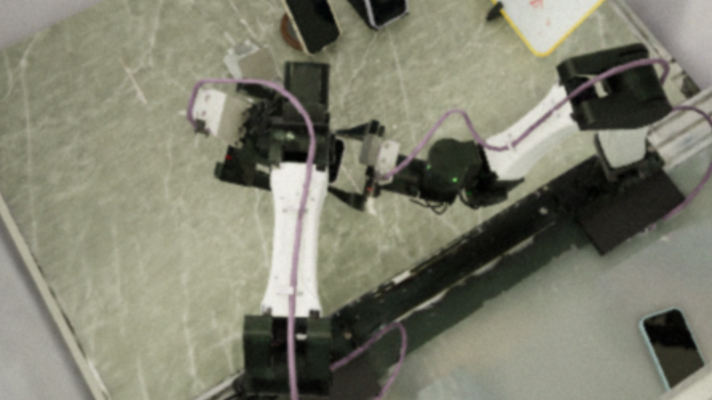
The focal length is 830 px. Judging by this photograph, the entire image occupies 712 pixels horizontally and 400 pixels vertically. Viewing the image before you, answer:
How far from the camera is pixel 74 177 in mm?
1386

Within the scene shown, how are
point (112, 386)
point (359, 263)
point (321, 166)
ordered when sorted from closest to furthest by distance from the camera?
point (321, 166) → point (112, 386) → point (359, 263)

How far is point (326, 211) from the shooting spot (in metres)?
1.387

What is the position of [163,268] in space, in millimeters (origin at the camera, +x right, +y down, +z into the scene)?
(-309, 110, 1339)

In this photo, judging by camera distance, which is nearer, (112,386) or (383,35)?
(112,386)

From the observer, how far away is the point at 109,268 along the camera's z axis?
1.335 metres

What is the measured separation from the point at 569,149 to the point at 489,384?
43.7cm

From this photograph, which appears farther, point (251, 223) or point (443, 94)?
point (443, 94)

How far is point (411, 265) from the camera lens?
1.361 m

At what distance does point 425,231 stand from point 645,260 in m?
0.369

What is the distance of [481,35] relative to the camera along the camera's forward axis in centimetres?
152.0

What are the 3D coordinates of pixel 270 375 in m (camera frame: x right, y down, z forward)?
(-0.090, 0.185, 0.880)

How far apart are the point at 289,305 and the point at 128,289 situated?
555mm

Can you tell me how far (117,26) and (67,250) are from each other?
421 mm

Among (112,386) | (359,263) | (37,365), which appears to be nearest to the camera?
(37,365)

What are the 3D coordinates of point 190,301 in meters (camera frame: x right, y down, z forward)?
(-0.262, 0.162, 1.322)

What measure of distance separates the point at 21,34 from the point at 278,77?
0.461 metres

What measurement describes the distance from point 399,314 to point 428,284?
0.069 metres

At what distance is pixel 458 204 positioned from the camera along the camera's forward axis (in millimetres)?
1402

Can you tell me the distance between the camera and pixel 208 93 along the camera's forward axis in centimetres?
104.7

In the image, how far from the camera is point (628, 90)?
40.84 inches

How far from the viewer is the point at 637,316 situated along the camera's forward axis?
135.2 cm
